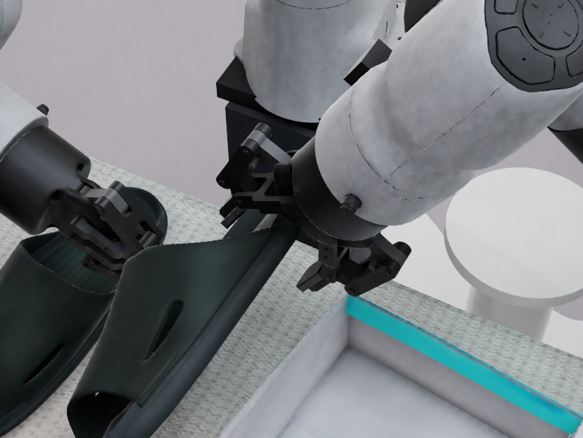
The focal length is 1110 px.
Who's farther from the camera here, the surface at (424, 84) or the dark sandal near (208, 285)? Answer: the dark sandal near (208, 285)
In this picture, how far from the camera is the surface at (441, 319)? No need to be exact. Don't use digits. Answer: one hundred three centimetres
how far is the dark sandal near (208, 285) from the surface at (308, 215) in real life
No need to be exact. Don't use digits. Answer: ten centimetres
How much distance lies between the surface at (441, 319) and the surface at (238, 88), point to point? No need to be exact. Don't use digits. Answer: thirty-four centimetres
